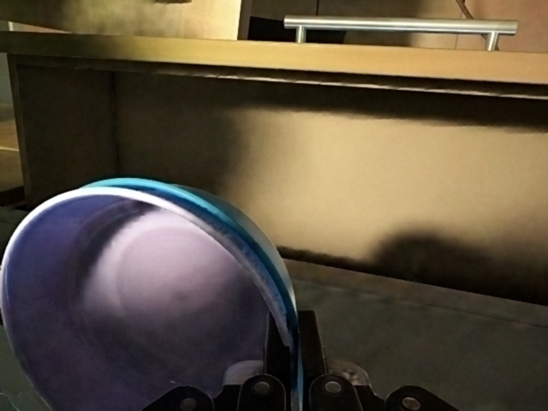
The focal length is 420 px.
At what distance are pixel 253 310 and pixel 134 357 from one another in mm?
66

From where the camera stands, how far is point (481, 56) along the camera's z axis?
272 millimetres

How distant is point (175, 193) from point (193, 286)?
54 mm

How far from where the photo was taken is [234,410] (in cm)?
10.9

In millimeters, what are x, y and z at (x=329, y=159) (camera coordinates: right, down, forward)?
(66, -55, 507)

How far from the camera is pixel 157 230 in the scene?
0.571ft

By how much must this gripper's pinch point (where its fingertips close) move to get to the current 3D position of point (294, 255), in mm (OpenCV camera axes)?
(20, 19, 401)

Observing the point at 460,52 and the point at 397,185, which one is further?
the point at 397,185

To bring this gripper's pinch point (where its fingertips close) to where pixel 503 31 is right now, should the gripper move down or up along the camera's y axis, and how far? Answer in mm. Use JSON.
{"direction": "up", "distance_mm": 190}

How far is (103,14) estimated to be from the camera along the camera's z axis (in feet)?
1.535

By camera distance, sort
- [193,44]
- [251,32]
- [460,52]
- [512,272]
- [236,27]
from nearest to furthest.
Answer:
[460,52] < [193,44] < [236,27] < [512,272] < [251,32]

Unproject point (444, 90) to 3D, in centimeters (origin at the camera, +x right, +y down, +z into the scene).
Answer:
(12.8, -8.6, 31.5)

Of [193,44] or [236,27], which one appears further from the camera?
[236,27]

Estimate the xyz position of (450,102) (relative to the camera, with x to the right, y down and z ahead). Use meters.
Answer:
(0.189, -0.110, 0.451)

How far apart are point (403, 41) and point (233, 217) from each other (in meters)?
1.086

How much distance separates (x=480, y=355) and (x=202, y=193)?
237mm

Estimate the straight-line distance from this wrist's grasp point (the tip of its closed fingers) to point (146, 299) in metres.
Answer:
0.070

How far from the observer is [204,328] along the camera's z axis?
0.600 feet

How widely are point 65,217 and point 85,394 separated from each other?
80 mm

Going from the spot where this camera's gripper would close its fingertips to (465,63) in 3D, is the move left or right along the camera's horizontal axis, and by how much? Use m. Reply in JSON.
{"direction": "right", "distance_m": 0.119}

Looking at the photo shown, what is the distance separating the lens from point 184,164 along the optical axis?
1.863 ft

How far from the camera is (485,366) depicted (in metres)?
0.288

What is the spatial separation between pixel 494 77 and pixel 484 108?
0.188 m

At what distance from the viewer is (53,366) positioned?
0.176 meters

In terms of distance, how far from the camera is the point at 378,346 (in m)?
0.308

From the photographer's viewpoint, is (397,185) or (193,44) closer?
(193,44)

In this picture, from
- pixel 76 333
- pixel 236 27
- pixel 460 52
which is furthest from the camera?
pixel 236 27
